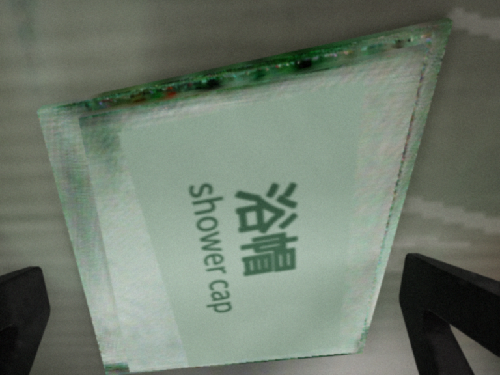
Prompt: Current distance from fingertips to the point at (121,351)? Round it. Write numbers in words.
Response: two inches

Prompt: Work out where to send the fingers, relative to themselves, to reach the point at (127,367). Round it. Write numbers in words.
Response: left: one inch, down: two inches and forward: one inch

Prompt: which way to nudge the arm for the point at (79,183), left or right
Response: left

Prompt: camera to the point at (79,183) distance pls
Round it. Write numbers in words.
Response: four inches

